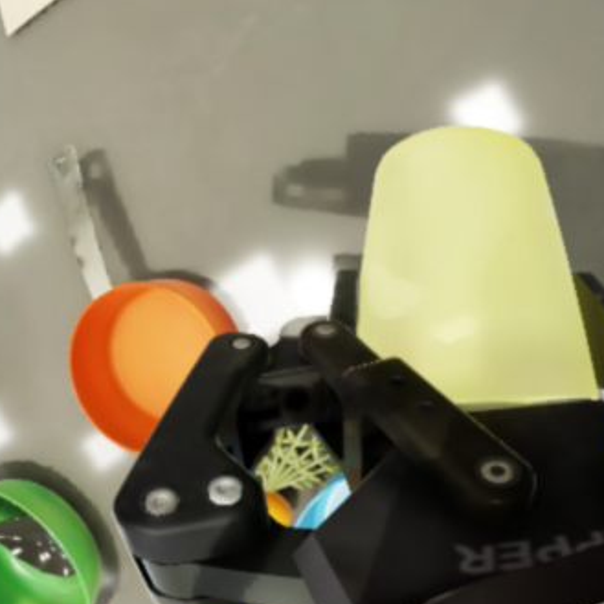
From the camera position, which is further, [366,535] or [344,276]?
[344,276]

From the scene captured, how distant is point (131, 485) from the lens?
77 millimetres

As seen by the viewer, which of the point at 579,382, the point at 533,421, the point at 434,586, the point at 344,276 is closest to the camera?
the point at 434,586

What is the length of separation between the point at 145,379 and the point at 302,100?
0.591 feet

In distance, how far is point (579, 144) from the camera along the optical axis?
26.3cm

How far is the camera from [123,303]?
0.296 metres

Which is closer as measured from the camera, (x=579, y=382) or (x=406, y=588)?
(x=406, y=588)

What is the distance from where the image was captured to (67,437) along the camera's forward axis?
0.317 meters

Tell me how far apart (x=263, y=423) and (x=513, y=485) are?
0.064m

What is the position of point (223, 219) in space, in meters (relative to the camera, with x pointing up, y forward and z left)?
(0.045, 0.291, 0.044)

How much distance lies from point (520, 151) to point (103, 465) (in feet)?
0.973

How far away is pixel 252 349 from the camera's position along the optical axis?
0.373ft

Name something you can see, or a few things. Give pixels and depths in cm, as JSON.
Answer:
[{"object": "orange-red round container", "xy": [140, 318], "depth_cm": 29.9}]

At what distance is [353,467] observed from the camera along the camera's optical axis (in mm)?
106

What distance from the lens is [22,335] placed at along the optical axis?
1.028 feet

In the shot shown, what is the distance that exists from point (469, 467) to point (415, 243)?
7.7 centimetres

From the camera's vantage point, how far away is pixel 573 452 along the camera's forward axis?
0.080 m

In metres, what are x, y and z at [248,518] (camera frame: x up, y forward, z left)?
(-0.031, 0.073, 0.009)
